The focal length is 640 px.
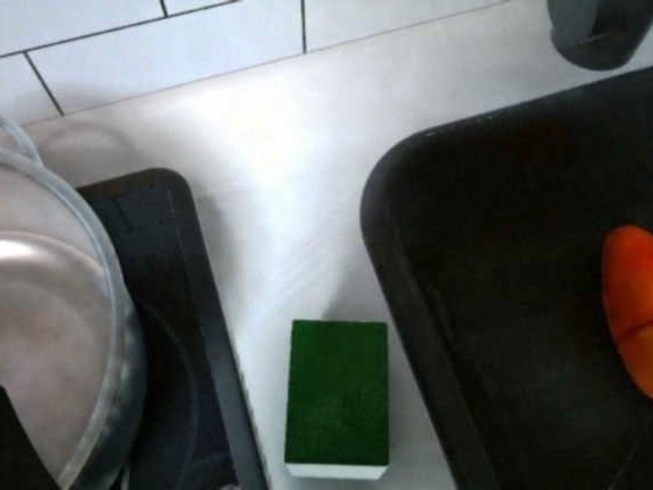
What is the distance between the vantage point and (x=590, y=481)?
24.8 cm

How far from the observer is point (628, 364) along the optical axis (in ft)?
0.819

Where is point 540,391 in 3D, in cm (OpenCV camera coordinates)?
(8.7, 6.0, 26.2)

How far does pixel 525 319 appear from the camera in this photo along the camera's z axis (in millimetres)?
276

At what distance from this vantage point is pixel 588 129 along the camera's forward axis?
0.256 metres

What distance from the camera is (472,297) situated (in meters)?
0.280

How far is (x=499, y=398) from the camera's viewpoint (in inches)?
10.29

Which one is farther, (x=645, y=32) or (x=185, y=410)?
(x=645, y=32)

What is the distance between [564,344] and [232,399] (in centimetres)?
14.9

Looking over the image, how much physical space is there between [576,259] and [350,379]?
0.533ft

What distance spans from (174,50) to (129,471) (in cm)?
14.7

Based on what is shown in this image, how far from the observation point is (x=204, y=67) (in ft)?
0.815

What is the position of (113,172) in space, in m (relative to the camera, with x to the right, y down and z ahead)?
(-0.079, -0.027, 0.236)

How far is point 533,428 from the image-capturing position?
0.841 feet

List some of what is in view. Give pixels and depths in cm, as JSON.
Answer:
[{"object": "green block", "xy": [348, 356], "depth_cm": 16.9}]

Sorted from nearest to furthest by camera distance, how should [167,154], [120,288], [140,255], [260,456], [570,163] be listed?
[120,288] → [260,456] → [140,255] → [167,154] → [570,163]

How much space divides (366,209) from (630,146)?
0.129 m

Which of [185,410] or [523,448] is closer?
[185,410]
